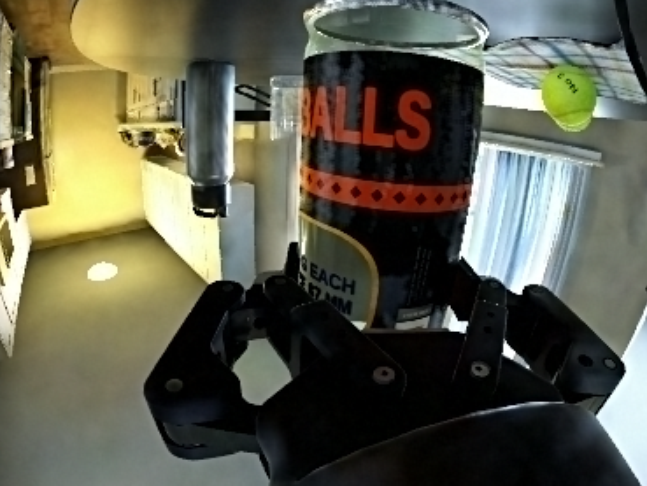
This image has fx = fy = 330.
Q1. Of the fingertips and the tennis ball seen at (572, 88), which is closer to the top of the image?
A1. the tennis ball seen at (572, 88)

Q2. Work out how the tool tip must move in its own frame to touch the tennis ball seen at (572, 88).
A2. 8.9 inches right / 4.8 inches up / 4.4 inches forward

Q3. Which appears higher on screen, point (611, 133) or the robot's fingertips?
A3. point (611, 133)

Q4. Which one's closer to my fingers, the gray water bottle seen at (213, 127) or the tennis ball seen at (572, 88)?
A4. tennis ball

